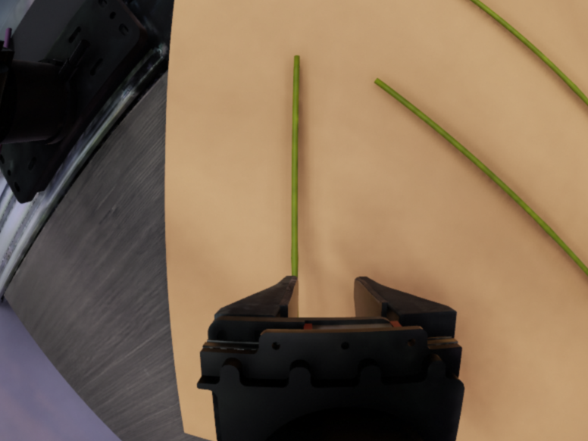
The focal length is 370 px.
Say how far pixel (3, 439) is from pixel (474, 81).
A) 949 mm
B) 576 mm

B)

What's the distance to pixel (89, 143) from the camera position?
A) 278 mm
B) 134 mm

A)

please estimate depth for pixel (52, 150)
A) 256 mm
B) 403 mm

A)

